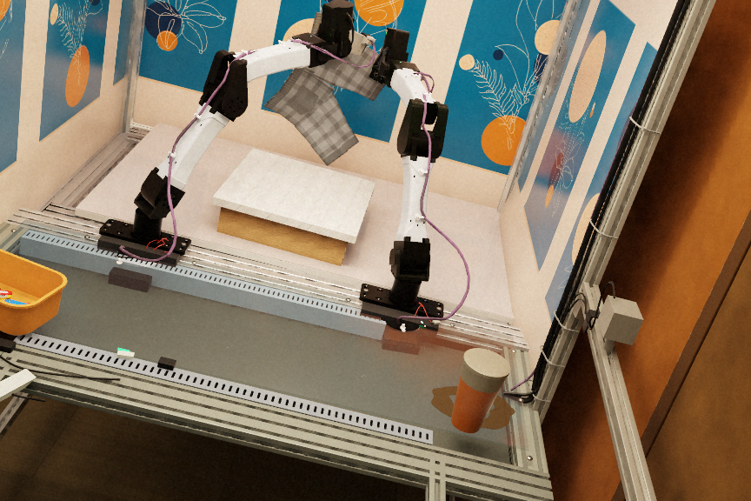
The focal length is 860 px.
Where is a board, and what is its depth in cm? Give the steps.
Position in the image: (282, 218)
Edges: (220, 186), (361, 225)
Size in pixels = √((361 - 220)² + (225 - 186)²) = 146 px
True size ≈ 36.2 cm
Depth = focal length · true size / size in pixels = 860 · 36.2 / 146 = 213.2 cm
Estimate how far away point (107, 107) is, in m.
2.501
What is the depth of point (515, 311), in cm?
210.8
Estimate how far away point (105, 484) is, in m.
2.349
